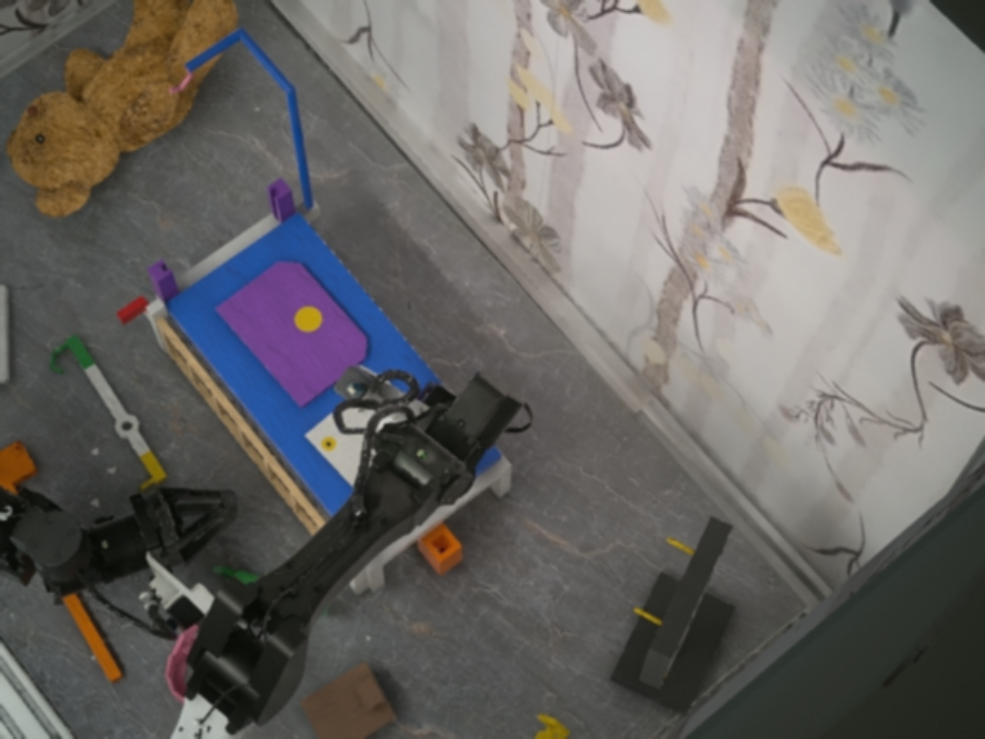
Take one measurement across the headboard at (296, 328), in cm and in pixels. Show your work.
Physical span ≈ 10.5 cm
Edge pixels: (260, 360), (331, 298)
Span in pixels = √((331 - 260)² + (360 - 298)²) = 94 px
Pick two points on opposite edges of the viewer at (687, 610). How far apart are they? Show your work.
Physical span ≈ 8.9 cm
Edge pixels: (651, 594), (726, 628)
Span in pixels = √((726 - 651)² + (628 - 594)²) = 82 px
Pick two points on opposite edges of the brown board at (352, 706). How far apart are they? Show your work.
Physical span ≈ 8.5 cm
Edge pixels: (315, 729), (381, 689)
Span in pixels = √((381 - 315)² + (729 - 689)²) = 77 px
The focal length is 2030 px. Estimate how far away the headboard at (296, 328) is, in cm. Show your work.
Distance from the camera = focal length · physical span / span in pixels = 2030 · 10.5 / 94 = 226.8 cm
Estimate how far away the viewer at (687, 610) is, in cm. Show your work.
Distance from the camera = focal length · physical span / span in pixels = 2030 · 8.9 / 82 = 220.3 cm
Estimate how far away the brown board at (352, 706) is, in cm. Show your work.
Distance from the camera = focal length · physical span / span in pixels = 2030 · 8.5 / 77 = 224.1 cm
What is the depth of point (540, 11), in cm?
196.8
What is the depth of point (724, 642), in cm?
220.7
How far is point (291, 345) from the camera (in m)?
2.215
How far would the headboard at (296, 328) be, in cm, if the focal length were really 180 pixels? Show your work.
Distance from the camera = focal length · physical span / span in pixels = 180 · 10.5 / 94 = 20.1 cm
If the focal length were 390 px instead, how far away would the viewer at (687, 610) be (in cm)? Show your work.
Distance from the camera = focal length · physical span / span in pixels = 390 · 8.9 / 82 = 42.3 cm
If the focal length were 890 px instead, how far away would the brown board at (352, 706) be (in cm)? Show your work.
Distance from the camera = focal length · physical span / span in pixels = 890 · 8.5 / 77 = 98.2 cm
